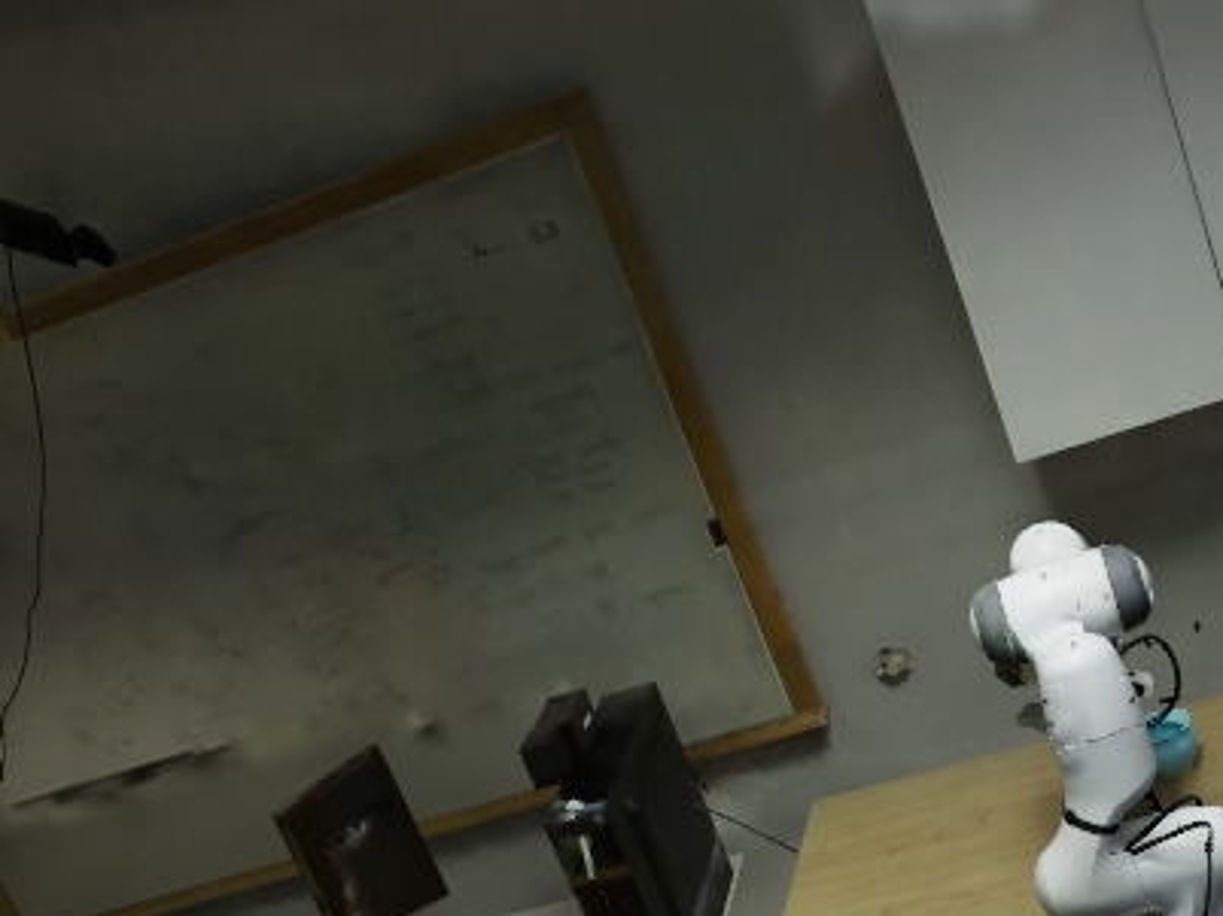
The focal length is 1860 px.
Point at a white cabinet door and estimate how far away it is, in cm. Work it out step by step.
Position in the image: (1026, 193)
Endpoints: (940, 225), (1180, 148)
Size in the image = √((1180 - 940)² + (225 - 148)²) = 252 px
Actual size ≈ 37.2 cm
Depth = focal length × actual size / size in the image = 1860 × 37.2 / 252 = 274.6 cm
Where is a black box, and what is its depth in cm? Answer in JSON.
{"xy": [640, 774], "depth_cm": 309.6}
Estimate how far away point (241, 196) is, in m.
3.272
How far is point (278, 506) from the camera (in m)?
3.489
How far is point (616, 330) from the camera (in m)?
3.284
